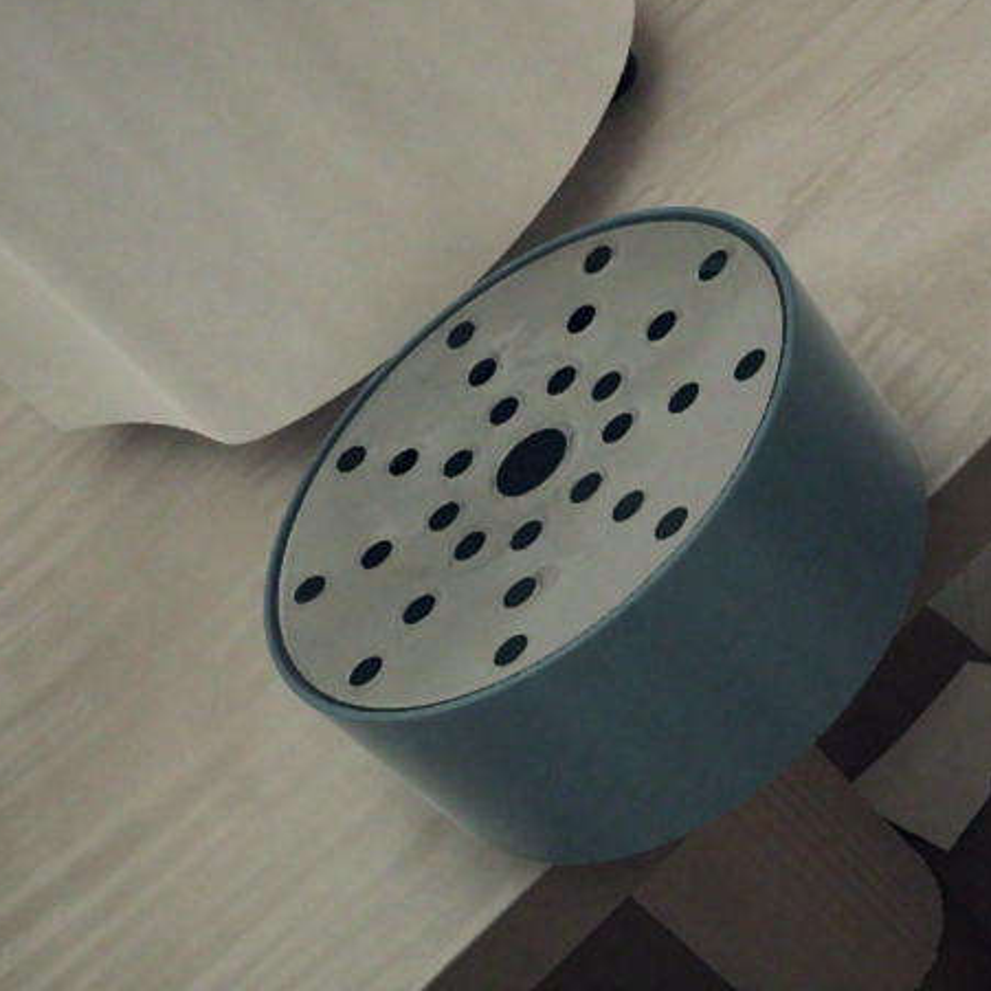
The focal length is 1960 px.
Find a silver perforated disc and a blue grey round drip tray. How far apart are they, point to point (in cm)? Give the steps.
Silver perforated disc: at (570, 603), depth ≈ 31.9 cm
Blue grey round drip tray: at (686, 708), depth ≈ 32.0 cm
Offset across the image ≈ 2.6 cm
Depth offset = 32.0 − 31.9 = 0.1 cm
Total distance = √(offset across the image² + depth offset²) = √(2.6² + 0.1²) = 2.6 cm
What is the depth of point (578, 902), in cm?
36.2
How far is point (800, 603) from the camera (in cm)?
32.4
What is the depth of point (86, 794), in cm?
46.1
